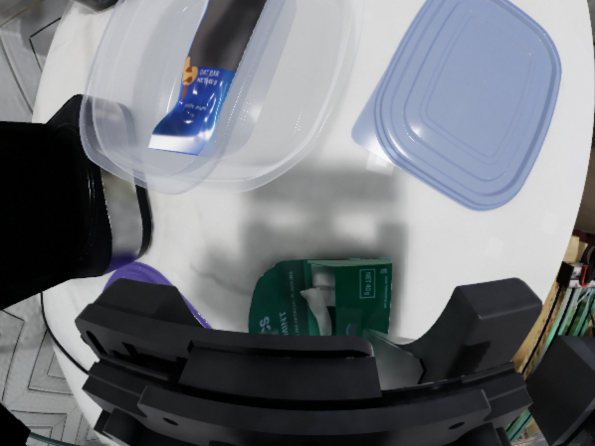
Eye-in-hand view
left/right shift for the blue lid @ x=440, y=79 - 74 mm to the right.
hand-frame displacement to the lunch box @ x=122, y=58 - 122 mm to the left / 170 mm up / 32 mm forward.
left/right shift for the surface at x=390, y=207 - 43 mm to the right.
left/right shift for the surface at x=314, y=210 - 3 mm to the left.
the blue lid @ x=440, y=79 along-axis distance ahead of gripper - 52 mm.
